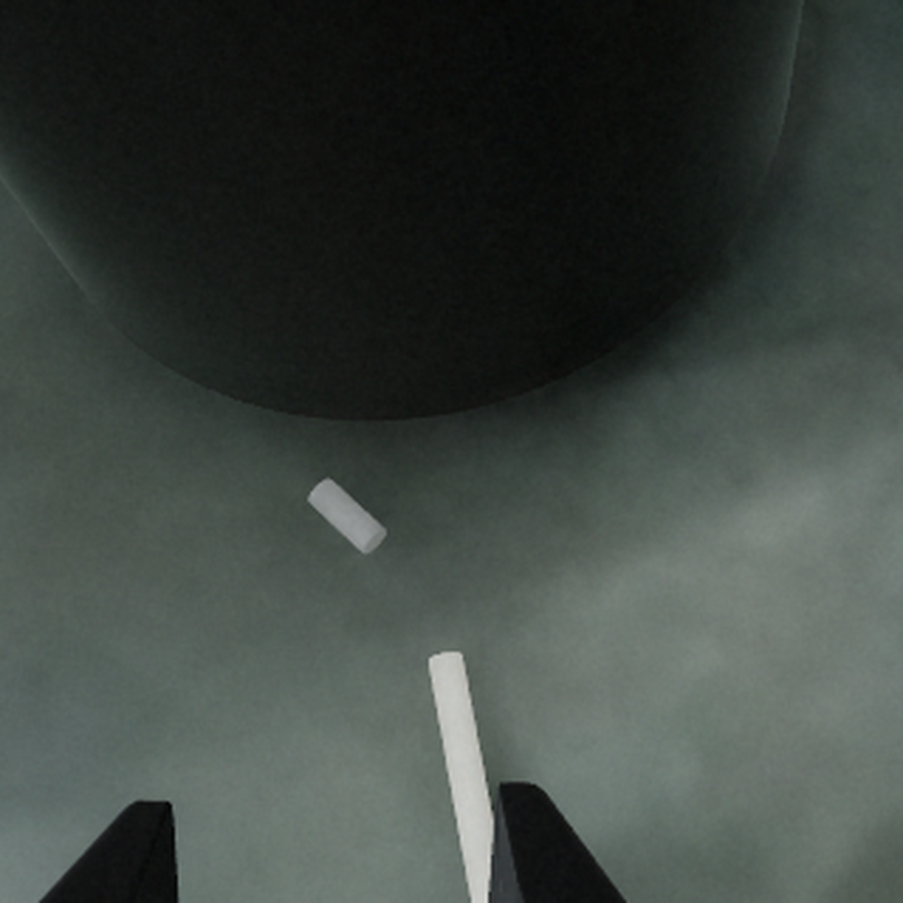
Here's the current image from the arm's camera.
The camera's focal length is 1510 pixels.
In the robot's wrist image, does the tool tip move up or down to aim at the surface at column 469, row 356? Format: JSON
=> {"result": "up"}
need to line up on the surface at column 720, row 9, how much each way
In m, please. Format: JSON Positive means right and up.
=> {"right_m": 0.030, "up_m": 0.052}
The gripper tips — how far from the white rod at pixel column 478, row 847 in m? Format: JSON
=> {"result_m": 0.041}
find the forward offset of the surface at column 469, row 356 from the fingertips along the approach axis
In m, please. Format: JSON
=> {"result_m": 0.059}
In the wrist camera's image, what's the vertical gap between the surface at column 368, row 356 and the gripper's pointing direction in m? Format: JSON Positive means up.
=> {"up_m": 0.014}
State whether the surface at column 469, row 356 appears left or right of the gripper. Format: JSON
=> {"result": "right"}
